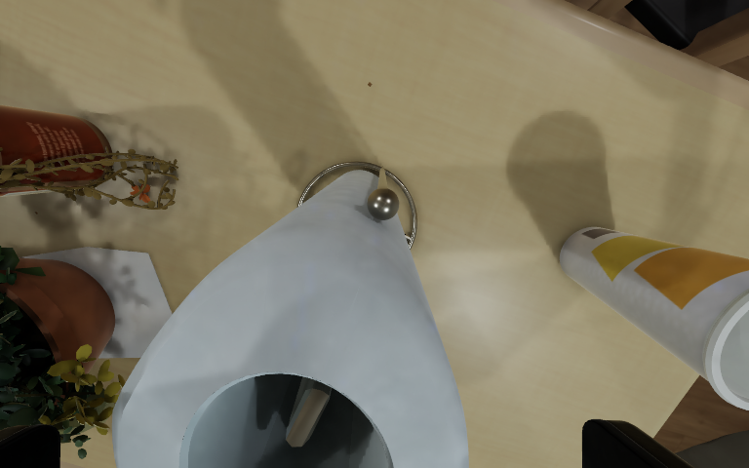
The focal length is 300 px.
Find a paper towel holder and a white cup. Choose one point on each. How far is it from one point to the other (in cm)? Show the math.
Paper towel holder: pixel (381, 203), depth ≈ 8.8 cm
White cup: pixel (685, 299), depth ≈ 19.4 cm
Gap across the image ≈ 20.5 cm
Depth gap = 19.4 - 8.8 = 10.6 cm
Total distance = √(gap across the image² + depth gap²) = √(20.5² + 10.6²) = 23.1 cm
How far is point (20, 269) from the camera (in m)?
0.276
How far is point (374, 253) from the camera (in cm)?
6.4
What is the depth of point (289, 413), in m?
0.088
